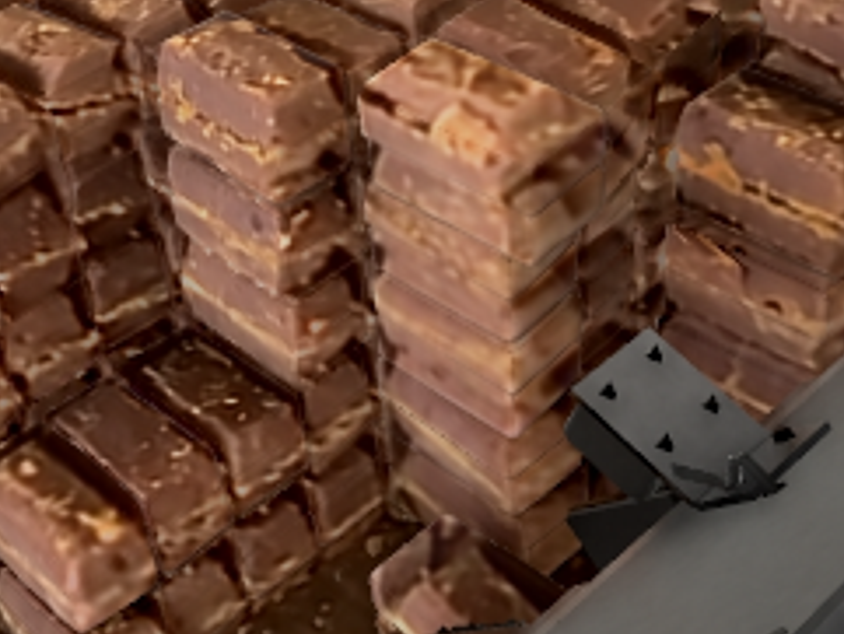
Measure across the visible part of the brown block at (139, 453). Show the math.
Physical size ~ 6.1 cm
Edge pixels: (87, 386), (209, 542)
Apparent size = sqrt((209 - 87)**2 + (542 - 386)**2) = 198 px
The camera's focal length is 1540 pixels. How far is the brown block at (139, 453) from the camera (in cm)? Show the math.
Distance from the camera = focal length * physical size / apparent size = 1540 * 6.1 / 198 = 47.4 cm
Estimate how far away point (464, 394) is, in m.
0.442
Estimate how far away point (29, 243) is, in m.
0.442
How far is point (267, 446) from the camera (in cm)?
45.1
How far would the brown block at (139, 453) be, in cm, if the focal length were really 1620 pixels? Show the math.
Distance from the camera = focal length * physical size / apparent size = 1620 * 6.1 / 198 = 49.9 cm
